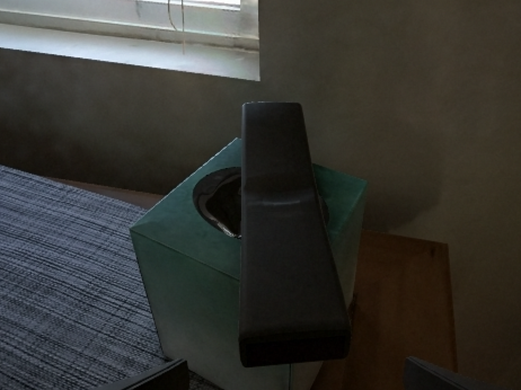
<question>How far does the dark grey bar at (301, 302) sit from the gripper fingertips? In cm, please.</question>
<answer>3.9 centimetres</answer>
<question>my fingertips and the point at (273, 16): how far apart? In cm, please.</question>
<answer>33.8 centimetres</answer>
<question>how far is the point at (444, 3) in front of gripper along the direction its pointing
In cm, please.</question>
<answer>29.1 centimetres</answer>
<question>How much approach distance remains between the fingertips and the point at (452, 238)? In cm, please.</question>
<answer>32.8 centimetres</answer>
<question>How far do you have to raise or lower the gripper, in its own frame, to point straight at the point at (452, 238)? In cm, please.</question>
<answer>18.6 centimetres down</answer>
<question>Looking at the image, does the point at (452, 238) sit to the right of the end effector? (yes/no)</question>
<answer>yes</answer>
